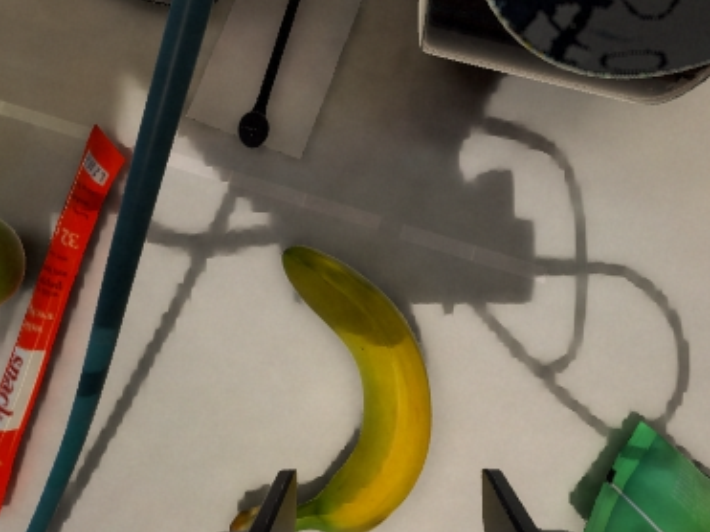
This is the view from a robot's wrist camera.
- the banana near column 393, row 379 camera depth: 19.7 cm
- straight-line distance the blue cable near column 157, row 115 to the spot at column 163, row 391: 20.9 cm
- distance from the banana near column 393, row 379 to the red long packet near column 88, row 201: 22.2 cm
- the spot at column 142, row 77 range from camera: 25.1 cm
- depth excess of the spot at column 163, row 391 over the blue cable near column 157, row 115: 15.3 cm
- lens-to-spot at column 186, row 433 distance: 24.6 cm
